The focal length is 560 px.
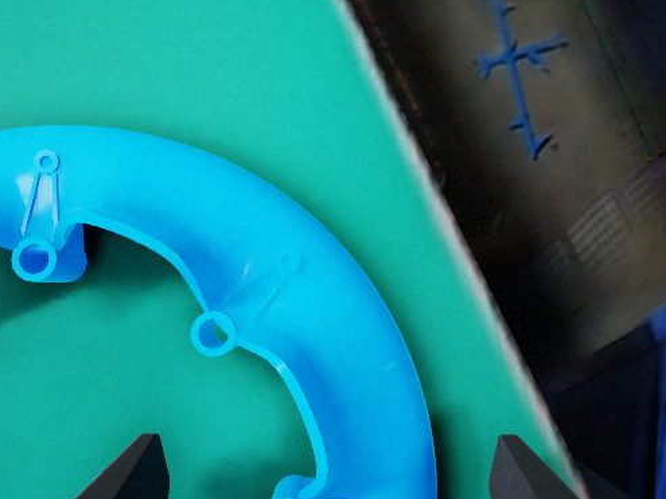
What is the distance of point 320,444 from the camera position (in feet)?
0.280

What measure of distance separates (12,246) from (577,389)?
860mm

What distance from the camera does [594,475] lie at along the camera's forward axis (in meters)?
0.580

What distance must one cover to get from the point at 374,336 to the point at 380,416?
0.55 inches

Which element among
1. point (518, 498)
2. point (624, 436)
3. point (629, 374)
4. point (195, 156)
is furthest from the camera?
point (629, 374)

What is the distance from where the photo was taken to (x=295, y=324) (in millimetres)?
99

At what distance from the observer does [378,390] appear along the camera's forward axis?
100 millimetres

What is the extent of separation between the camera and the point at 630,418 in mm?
654

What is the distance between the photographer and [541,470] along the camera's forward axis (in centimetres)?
8.5

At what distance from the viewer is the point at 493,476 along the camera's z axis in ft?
0.329

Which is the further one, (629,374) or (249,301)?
(629,374)

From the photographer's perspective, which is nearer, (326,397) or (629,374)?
(326,397)

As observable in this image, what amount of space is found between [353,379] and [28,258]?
0.063m

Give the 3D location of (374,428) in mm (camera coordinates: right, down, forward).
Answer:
(7, 31, 98)

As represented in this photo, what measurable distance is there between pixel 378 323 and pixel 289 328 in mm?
17

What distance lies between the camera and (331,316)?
3.96 inches

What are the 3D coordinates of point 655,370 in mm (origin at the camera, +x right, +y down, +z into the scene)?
(438, 164, 761)

